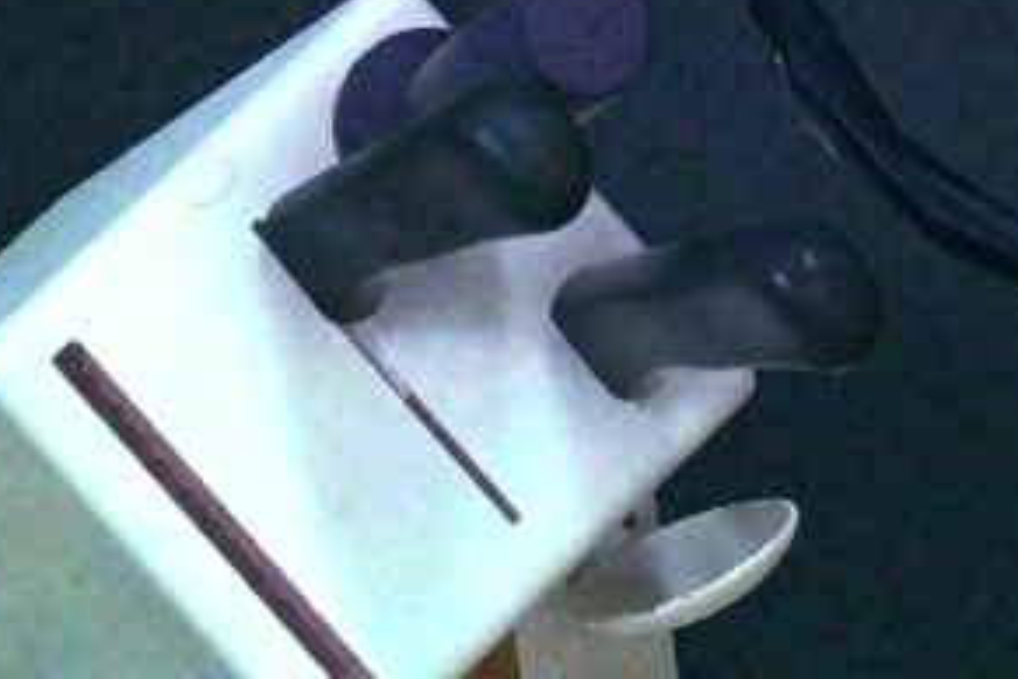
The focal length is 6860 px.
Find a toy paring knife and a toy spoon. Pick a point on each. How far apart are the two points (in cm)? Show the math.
Toy paring knife: at (704, 306), depth ~ 75.3 cm
Toy spoon: at (694, 572), depth ~ 82.8 cm
Offset across the image ~ 3.6 cm
Depth offset = 82.8 - 75.3 = 7.5 cm
Distance = sqrt(offset across the image**2 + depth offset**2) = sqrt(3.6**2 + 7.5**2) = 8.3 cm
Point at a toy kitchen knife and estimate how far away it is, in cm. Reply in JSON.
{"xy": [358, 229], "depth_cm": 75.8}
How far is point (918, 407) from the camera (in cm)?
91.3
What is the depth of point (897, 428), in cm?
91.1
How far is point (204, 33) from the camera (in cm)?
95.9
